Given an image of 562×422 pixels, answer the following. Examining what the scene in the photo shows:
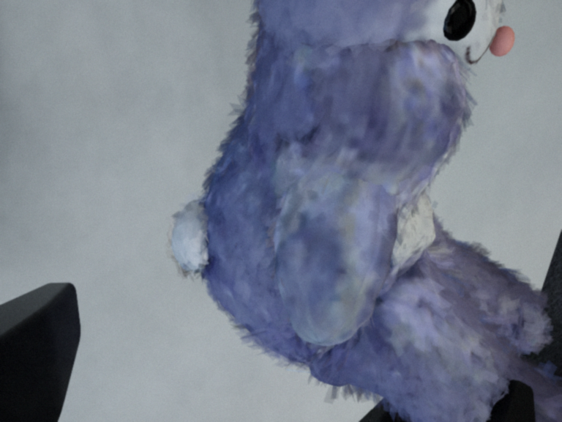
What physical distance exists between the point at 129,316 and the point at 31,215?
0.120 metres

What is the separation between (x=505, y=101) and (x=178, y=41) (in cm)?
32.0

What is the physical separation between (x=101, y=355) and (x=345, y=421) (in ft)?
1.155

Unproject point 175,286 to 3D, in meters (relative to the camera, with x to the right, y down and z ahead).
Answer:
(-0.079, 0.056, 0.470)

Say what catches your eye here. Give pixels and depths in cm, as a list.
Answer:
- purple rabbit doll [387,314]: 24.8 cm

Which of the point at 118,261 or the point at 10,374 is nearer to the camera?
the point at 10,374

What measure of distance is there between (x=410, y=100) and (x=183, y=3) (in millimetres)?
197

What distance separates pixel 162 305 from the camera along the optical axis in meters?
0.473

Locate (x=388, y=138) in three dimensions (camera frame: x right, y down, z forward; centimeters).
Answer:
(3.6, -2.4, 20.9)

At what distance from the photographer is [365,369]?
0.841 ft

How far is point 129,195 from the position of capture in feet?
1.335

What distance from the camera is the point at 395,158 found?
0.213 metres

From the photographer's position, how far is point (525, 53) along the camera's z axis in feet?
1.752

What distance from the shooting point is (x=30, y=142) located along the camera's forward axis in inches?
13.94

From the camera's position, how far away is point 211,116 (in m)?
0.406

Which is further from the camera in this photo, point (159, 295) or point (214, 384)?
point (214, 384)

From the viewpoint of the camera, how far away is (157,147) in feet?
1.307

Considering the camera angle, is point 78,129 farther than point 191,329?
No
